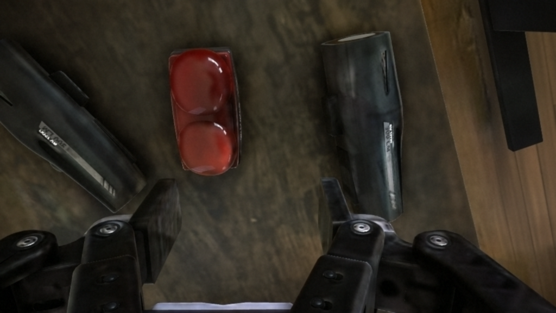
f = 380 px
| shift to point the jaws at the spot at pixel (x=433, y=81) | right 10.0 cm and up 3.6 cm |
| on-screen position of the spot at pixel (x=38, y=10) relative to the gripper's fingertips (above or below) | above |
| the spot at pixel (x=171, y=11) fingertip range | 11.7 cm |
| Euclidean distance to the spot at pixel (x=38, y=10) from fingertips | 15.9 cm |
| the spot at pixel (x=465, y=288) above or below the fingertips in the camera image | below |
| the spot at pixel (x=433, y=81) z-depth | 21.7 cm |
